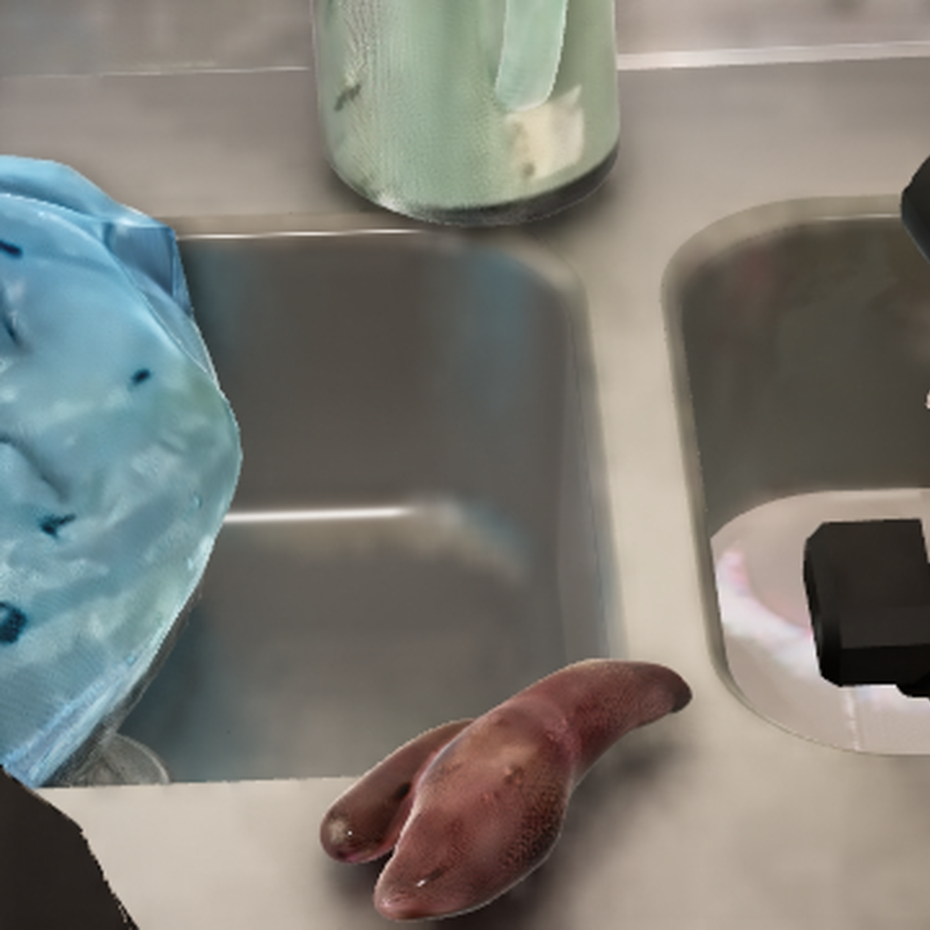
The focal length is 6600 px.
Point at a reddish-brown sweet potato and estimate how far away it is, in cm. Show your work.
Position in the image: (474, 835)
Edges: (462, 731), (562, 825)
Size in the image = √((562 - 462)² + (825 - 731)²) = 137 px
Actual size ≈ 4.4 cm
Depth = focal length × actual size / size in the image = 6600 × 4.4 / 137 = 212.0 cm
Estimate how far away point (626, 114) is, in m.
2.504
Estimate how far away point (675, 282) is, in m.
2.416
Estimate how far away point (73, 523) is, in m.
2.369
